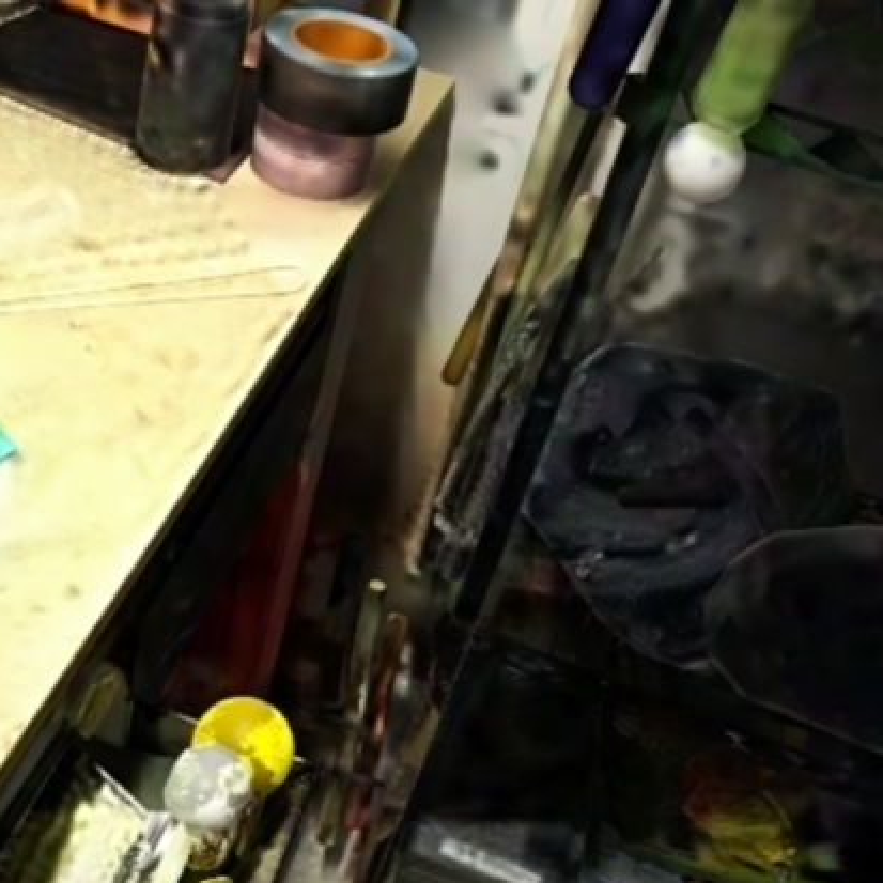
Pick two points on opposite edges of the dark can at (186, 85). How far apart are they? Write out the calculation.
True size ≈ 8.3 cm
Edge pixels: (143, 80), (239, 92)
Apparent size = √((239 − 143)² + (92 − 80)²) = 97 px
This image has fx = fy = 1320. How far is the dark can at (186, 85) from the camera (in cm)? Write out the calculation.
Depth = focal length × true size / apparent size = 1320 × 8.3 / 97 = 112.9 cm
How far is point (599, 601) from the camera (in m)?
1.26
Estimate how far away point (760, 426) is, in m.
1.20
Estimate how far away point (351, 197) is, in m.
1.21
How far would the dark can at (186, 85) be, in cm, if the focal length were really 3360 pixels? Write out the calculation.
Depth = focal length × true size / apparent size = 3360 × 8.3 / 97 = 287.5 cm
